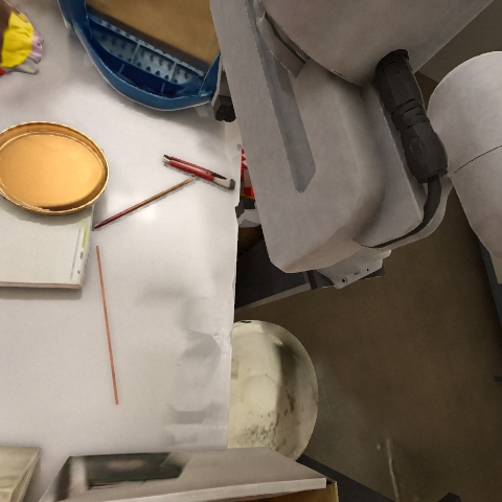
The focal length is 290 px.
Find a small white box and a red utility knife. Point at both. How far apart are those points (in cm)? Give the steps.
Small white box: pixel (32, 250), depth ≈ 39.0 cm
Red utility knife: pixel (199, 173), depth ≈ 55.5 cm
Gap across the image ≈ 23.9 cm
Depth gap = 55.5 − 39.0 = 16.5 cm
Distance = √(gap across the image² + depth gap²) = √(23.9² + 16.5²) = 29.0 cm
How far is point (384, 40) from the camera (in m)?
0.096
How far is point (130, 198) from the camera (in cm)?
49.6
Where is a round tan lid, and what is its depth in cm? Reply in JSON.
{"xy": [47, 181], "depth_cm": 42.1}
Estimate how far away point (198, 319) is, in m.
0.484
